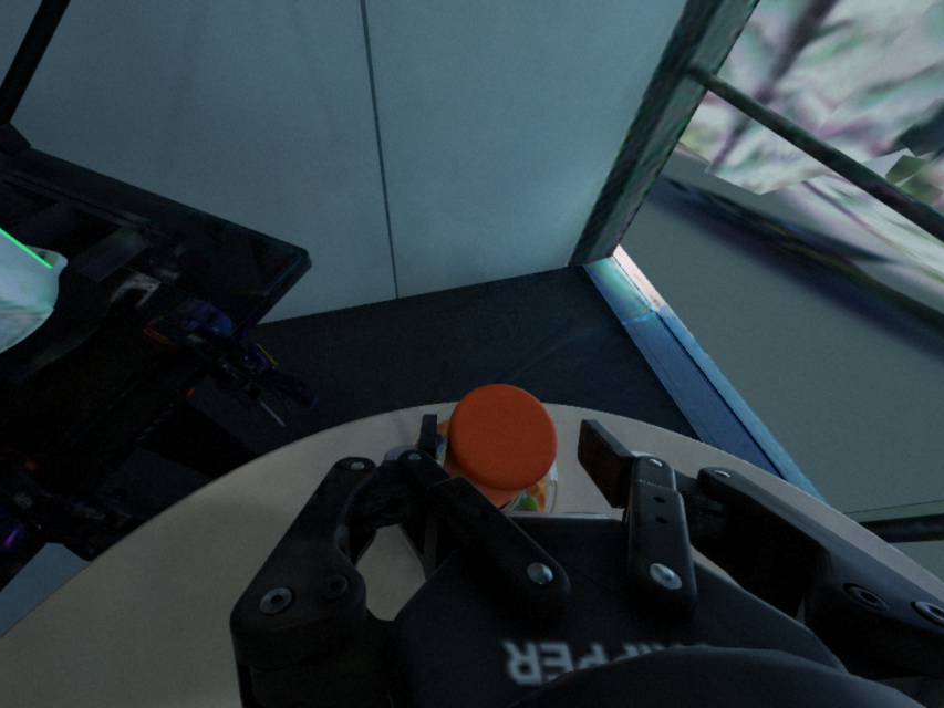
With respect to the fingers, the spot at pixel (317, 482) is located on the left.
To bring the tool in line with the spot at pixel (118, 457), nudge it left.
Taken left-right from the claw, the spot at pixel (148, 385) is located 0.367 meters left.
